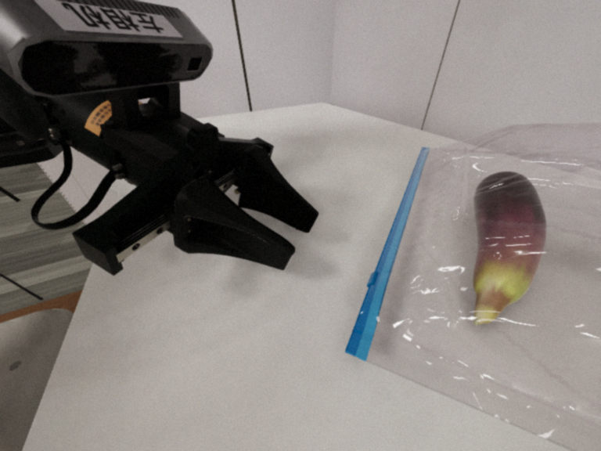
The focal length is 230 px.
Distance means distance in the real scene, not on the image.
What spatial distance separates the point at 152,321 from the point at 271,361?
9.1cm

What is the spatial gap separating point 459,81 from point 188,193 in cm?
52.8

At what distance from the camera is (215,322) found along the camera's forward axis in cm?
15.7

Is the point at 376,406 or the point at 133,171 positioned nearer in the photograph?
the point at 376,406

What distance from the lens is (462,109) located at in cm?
43.0

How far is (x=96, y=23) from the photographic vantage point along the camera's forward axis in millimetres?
81

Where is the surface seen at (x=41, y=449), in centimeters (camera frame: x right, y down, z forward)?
(-12.3, 10.7, 10.9)

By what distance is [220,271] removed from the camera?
0.194 m

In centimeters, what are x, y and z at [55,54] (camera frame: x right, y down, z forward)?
(-7.9, -5.6, 7.4)

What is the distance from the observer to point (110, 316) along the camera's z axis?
0.537ft

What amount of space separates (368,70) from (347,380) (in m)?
0.711

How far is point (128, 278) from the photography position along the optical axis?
0.630ft

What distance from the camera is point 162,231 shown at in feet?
0.440

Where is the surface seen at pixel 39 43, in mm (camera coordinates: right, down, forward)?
(-79, -55, 69)

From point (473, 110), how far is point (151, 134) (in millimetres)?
510

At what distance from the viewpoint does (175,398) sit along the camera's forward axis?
12.3 cm

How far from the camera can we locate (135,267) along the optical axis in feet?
0.662

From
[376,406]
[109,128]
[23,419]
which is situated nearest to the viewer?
[376,406]

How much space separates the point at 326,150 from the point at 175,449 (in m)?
0.409

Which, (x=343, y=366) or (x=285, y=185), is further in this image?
(x=285, y=185)

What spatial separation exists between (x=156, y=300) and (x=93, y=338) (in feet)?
0.130

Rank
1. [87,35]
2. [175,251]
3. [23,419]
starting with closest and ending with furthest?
[87,35], [175,251], [23,419]
